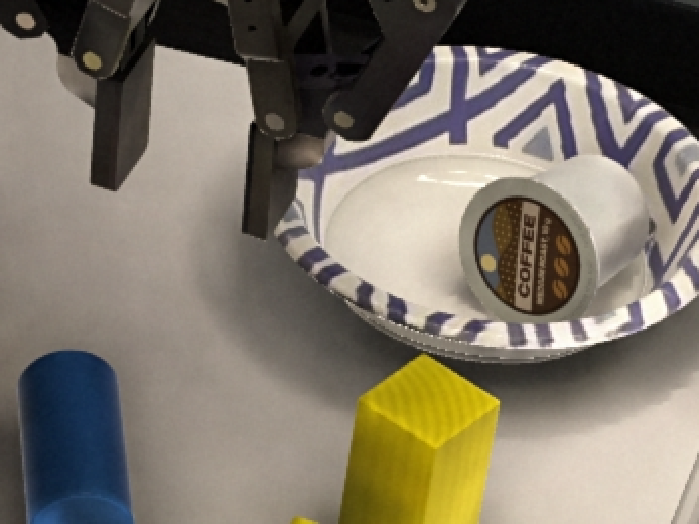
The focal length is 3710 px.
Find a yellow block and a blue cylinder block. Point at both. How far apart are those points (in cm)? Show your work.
Yellow block: pixel (409, 432), depth ≈ 102.6 cm
Blue cylinder block: pixel (73, 450), depth ≈ 104.4 cm
Difference in the image plane ≈ 9.6 cm
Depth difference = 104.4 - 102.6 = 1.8 cm
Straight-line distance = sqrt(difference in the image plane^2 + depth difference^2) = sqrt(9.6^2 + 1.8^2) = 9.8 cm
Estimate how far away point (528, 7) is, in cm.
244.7
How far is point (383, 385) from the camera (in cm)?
103.9
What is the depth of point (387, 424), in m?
1.030
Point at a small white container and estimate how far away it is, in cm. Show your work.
Pixel: (522, 234)
Edges: (463, 271), (648, 217)
Span in the image = sqrt((648 - 463)^2 + (271 - 217)^2) = 193 px
True span ≈ 6.1 cm
Depth = focal length * true span / span in the image = 3710 * 6.1 / 193 = 117.3 cm
